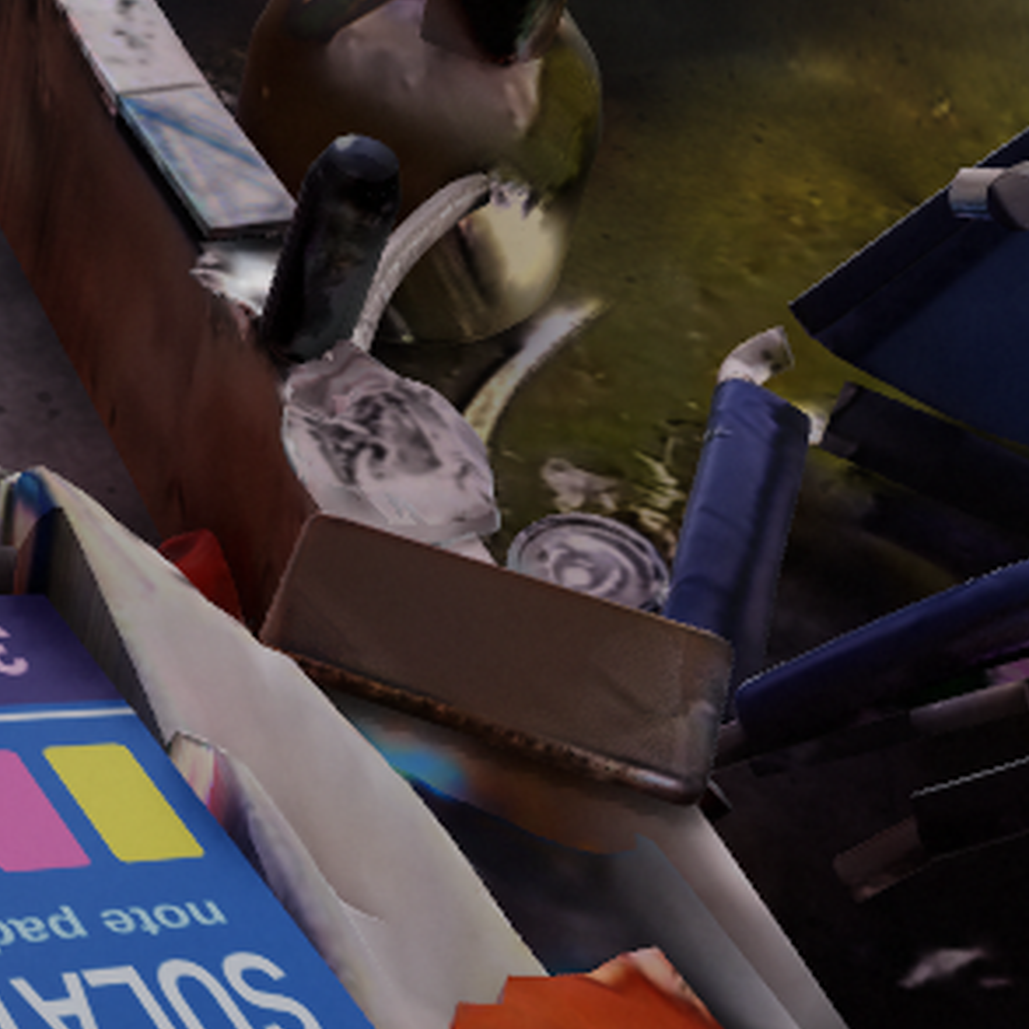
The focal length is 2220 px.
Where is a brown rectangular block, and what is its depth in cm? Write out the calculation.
Location: (558, 701)
Opposite edges: (280, 581), (720, 727)
Size in pixels = √((720 - 280)² + (727 - 581)²) = 464 px
Physical size ≈ 16.5 cm
Distance = focal length · physical size / size in pixels = 2220 · 16.5 / 464 = 78.9 cm
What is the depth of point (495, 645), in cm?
79.2
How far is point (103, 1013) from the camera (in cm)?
54.1
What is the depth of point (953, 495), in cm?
156.5
